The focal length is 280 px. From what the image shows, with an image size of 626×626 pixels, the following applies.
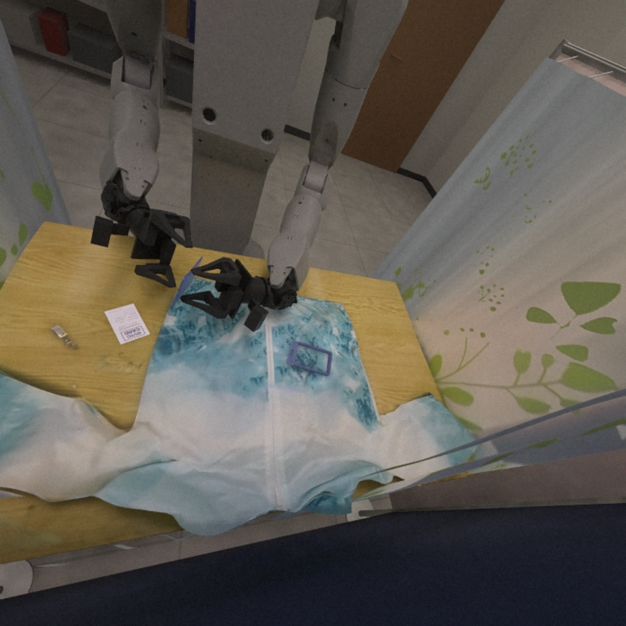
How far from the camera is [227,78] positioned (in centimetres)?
51.4

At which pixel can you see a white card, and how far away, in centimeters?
(129, 319), 57.8 centimeters

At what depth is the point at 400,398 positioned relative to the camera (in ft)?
2.39

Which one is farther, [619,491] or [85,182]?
[85,182]

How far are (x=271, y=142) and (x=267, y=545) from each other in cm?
99.4

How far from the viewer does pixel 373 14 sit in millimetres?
531

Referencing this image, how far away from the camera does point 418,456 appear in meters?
0.63

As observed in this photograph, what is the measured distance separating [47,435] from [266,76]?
2.338 feet

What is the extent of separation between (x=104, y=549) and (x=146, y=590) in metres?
0.65

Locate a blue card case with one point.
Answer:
[306, 352]

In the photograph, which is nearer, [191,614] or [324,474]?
[191,614]

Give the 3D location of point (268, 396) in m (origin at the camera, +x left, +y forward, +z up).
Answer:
(0.095, 0.591, -0.179)

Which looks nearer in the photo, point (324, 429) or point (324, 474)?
point (324, 474)

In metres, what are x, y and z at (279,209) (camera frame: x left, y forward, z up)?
(0.282, 2.293, 0.865)

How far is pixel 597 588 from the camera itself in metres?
0.21

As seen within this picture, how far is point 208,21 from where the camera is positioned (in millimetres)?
451

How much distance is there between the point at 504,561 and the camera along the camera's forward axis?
30.2 cm

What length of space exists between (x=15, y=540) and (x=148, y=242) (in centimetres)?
46.5

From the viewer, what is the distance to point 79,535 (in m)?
0.39
